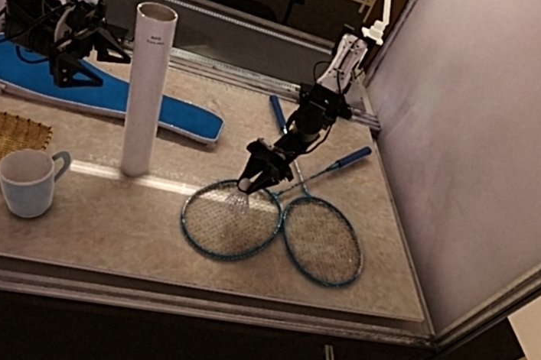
(1) Tell me which of the white shuttlecock tube near <147, 85> and the blue badminton racket near <365, 151> sits nearer to the lens.
Solution: the white shuttlecock tube
(2) Could you tell me the width of the white shuttlecock tube near <147, 85>?
Solution: about 6.3 cm
(3) The light blue mug near <16, 174> is how far from the white shuttlecock tube near <147, 85>?
Solution: about 29.3 cm
